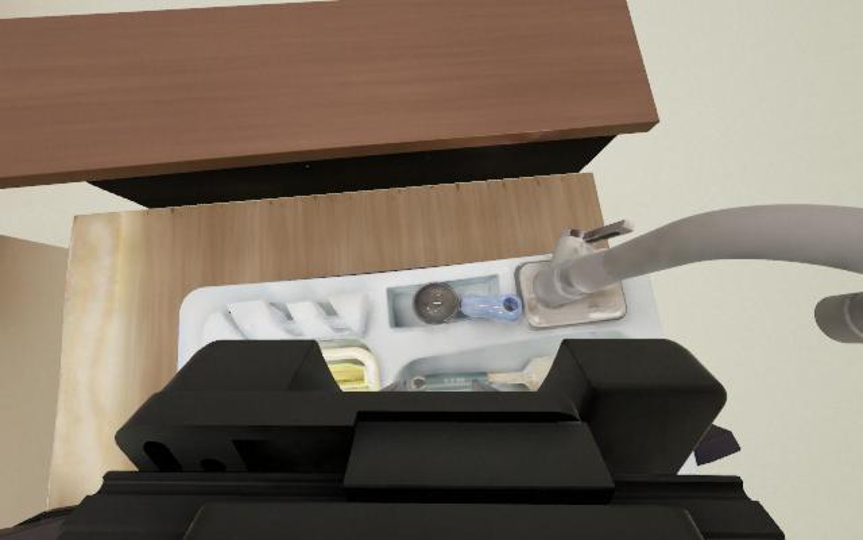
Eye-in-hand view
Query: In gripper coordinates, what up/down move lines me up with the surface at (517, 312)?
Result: down by 1.5 cm
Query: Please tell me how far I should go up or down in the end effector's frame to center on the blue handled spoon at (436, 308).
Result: down by 3.1 cm
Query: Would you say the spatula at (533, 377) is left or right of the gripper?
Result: right
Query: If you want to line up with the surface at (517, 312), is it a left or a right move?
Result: right
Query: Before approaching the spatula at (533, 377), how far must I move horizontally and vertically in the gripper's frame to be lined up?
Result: right by 9.2 cm and down by 10.8 cm
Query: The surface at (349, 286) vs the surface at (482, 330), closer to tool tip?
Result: the surface at (482, 330)
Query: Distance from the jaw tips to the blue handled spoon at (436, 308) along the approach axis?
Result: 10.6 cm
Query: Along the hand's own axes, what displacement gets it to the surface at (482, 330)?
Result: right by 3.6 cm, down by 3.9 cm and forward by 8.8 cm
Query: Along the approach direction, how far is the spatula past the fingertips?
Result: 10.1 cm
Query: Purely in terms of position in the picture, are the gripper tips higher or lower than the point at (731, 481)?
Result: higher
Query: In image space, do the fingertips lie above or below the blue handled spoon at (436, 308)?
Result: below
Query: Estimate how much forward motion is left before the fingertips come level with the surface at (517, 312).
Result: 8.1 cm
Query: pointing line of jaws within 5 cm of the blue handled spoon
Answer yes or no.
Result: yes
